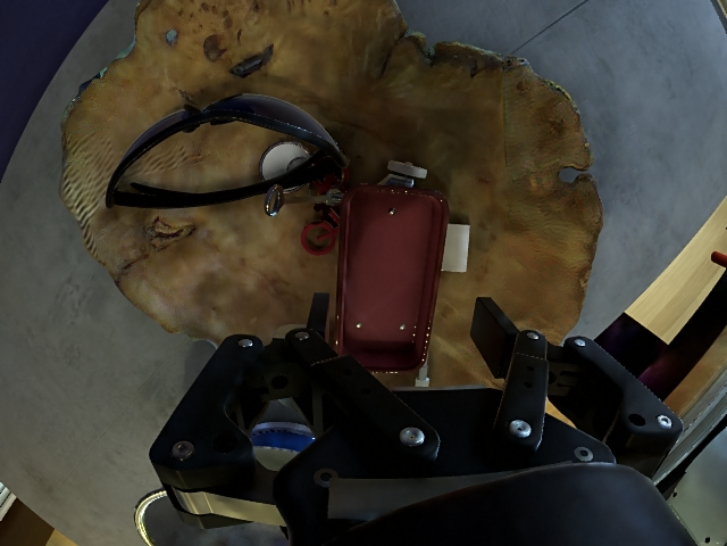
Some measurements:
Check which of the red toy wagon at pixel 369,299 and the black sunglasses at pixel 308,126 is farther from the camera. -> The red toy wagon
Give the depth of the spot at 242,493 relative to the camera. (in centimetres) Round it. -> 7 cm
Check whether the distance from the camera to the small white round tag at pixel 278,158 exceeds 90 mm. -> Yes
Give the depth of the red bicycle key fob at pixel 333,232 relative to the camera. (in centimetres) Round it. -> 21 cm
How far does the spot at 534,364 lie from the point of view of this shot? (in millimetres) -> 97 mm
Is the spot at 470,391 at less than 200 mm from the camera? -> Yes
